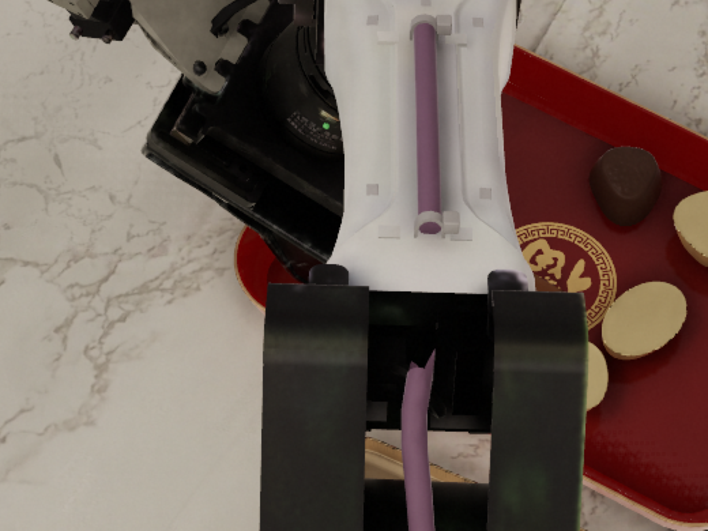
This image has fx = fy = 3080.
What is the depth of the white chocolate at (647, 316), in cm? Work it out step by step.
Physical size ≈ 4.0 cm
Opposite edges: (603, 339), (684, 298)
Apparent size = √((684 − 603)² + (339 − 298)²) = 91 px
Distance from the camera = focal length × physical size / apparent size = 3080 × 4.0 / 91 = 135.4 cm
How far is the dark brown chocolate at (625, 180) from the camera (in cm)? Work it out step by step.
Physical size ≈ 3.2 cm
Opposite edges: (610, 149), (644, 217)
Apparent size = √((644 − 610)² + (217 − 149)²) = 76 px
Distance from the camera = focal length × physical size / apparent size = 3080 × 3.2 / 76 = 129.7 cm
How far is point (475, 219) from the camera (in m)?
0.90
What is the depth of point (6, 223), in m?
1.33
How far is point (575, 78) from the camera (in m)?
1.33
